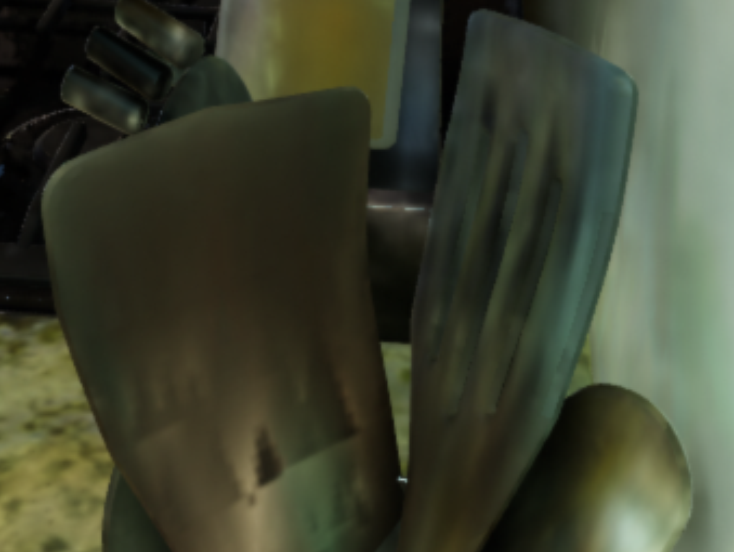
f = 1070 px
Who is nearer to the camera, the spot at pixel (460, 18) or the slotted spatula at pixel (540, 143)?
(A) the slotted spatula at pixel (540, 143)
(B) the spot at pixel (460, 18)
(A) the slotted spatula at pixel (540, 143)

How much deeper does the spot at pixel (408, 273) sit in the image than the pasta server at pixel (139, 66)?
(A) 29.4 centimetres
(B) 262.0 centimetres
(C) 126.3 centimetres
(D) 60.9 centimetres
(A) 29.4 centimetres

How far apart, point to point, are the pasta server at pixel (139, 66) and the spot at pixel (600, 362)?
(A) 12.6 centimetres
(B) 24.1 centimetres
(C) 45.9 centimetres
(B) 24.1 centimetres

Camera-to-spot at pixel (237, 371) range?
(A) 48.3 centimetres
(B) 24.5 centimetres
(B) 24.5 centimetres

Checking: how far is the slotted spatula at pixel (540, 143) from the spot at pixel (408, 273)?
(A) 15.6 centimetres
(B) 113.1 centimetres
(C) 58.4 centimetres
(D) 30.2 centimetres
(D) 30.2 centimetres

